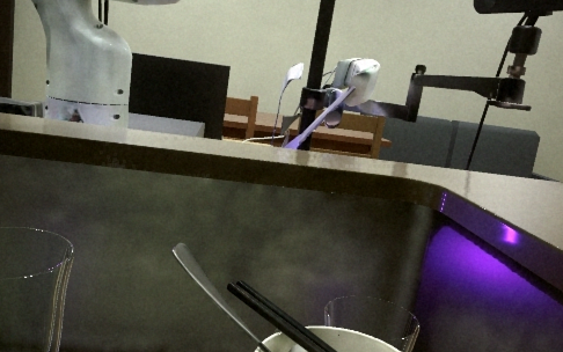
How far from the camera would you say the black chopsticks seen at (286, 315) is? Around 39.1 centimeters.
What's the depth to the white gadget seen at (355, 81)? Around 87.0 centimeters.
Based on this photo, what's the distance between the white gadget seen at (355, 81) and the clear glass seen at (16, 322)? Around 65.5 centimeters.
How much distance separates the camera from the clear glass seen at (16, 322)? Around 33.9 centimeters.
